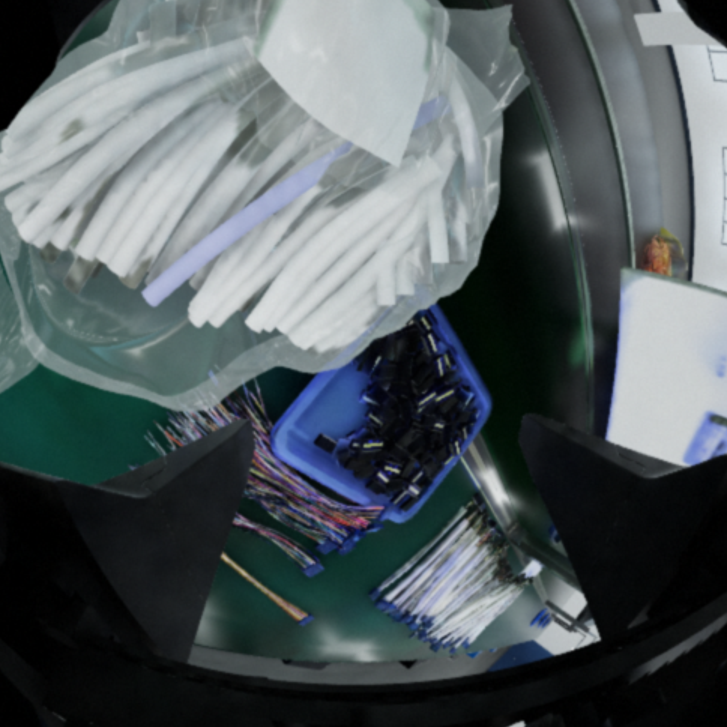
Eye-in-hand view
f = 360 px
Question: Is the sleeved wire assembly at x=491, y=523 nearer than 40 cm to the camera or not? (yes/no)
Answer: no

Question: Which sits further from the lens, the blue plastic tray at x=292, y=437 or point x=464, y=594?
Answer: point x=464, y=594

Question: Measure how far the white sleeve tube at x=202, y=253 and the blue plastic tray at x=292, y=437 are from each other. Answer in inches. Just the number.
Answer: 7.1

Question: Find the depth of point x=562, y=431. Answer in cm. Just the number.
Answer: 8.8

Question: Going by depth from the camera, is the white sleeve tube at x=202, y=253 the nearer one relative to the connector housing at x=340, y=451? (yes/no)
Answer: yes

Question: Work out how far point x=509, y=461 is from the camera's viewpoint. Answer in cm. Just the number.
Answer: 60.7

